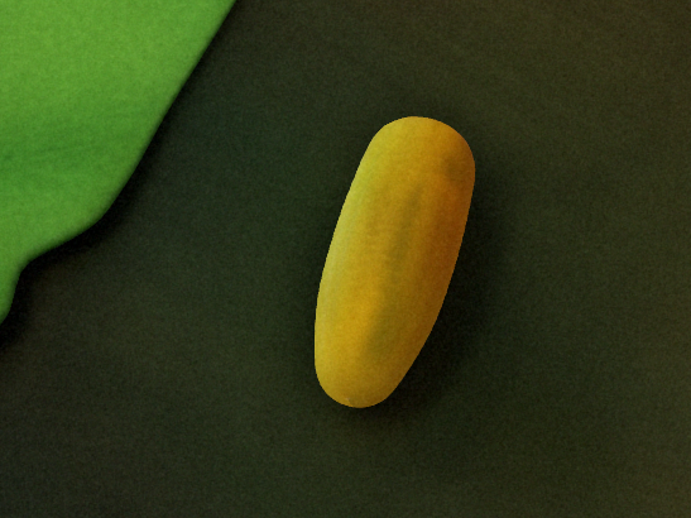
Width-wise, the yellow rounded cylinder at (413,239) comes in at 19 millimetres.
The z-distance from the camera to the yellow rounded cylinder at (413,239) is 354 millimetres.
